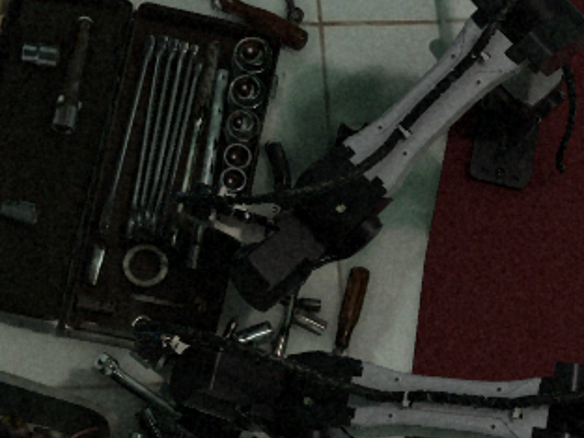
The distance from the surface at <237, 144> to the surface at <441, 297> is 0.29 m.
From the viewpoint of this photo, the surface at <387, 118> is 1.49 m away.
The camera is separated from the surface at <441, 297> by 1.83 m.
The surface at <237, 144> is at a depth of 1.83 m.
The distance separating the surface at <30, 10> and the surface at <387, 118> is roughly 0.56 m.
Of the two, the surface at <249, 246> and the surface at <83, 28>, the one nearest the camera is the surface at <249, 246>.
